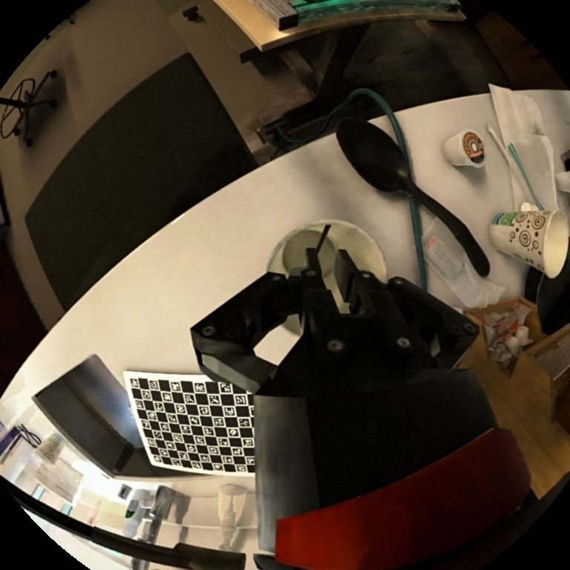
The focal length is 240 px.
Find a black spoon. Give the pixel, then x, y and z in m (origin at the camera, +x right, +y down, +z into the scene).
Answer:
(381, 166), at (0.109, -0.134, 0.232)

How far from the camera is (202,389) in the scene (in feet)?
1.01

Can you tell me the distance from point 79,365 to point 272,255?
0.78 meters

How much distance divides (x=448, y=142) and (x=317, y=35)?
1.09 metres

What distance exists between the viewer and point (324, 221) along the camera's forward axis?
0.472 ft

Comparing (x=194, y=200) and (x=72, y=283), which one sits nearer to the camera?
(x=194, y=200)

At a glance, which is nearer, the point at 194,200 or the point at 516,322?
the point at 516,322

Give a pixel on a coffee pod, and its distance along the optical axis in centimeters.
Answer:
(459, 152), 19.6 centimeters

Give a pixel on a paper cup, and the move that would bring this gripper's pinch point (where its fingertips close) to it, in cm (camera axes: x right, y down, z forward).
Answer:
(550, 243), offset (34.8, -4.2, 0.9)

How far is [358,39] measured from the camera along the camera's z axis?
38.6 cm

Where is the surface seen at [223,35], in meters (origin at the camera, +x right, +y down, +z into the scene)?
(-0.268, -1.094, 0.599)

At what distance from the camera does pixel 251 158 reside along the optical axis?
39.02 inches

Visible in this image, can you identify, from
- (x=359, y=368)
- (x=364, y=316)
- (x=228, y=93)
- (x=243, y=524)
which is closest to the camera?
(x=359, y=368)

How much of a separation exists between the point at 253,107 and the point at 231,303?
1191 mm

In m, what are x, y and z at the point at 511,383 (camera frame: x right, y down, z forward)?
(0.283, 0.123, 0.181)

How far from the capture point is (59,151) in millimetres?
873

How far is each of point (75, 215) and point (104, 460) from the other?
132.5 cm

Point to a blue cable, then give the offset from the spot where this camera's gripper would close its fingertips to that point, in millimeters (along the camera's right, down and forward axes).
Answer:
(384, 103), offset (89, -199, 36)

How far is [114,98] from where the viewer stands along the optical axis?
819mm

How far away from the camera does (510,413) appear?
172 millimetres

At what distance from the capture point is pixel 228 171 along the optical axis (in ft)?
3.28
